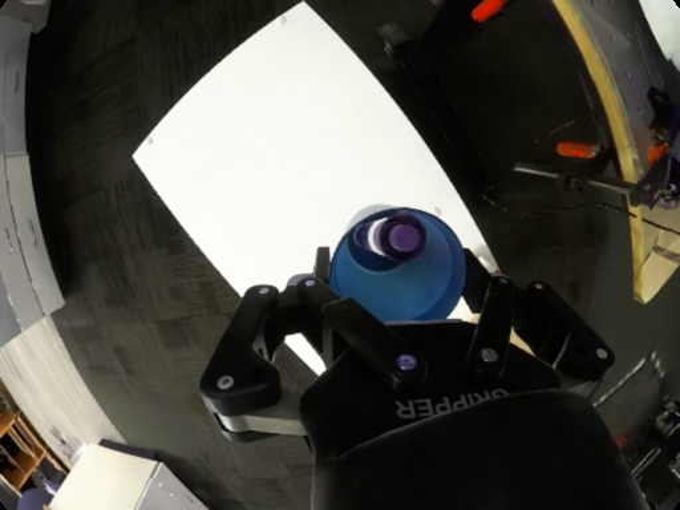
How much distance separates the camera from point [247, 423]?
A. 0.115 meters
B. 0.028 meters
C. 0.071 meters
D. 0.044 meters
C. 0.071 meters
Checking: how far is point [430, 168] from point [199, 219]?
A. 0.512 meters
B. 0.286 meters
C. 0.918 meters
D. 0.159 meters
B. 0.286 meters
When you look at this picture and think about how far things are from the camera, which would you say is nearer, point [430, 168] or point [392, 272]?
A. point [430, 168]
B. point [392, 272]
B. point [392, 272]
